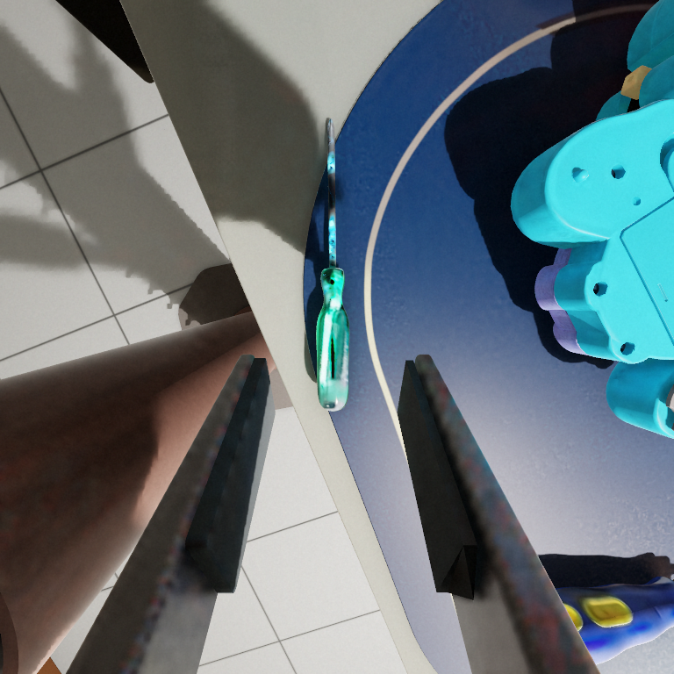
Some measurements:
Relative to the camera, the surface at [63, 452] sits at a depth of seven inches.
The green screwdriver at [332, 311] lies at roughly five inches from the camera.
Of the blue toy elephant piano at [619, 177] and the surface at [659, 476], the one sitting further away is the surface at [659, 476].
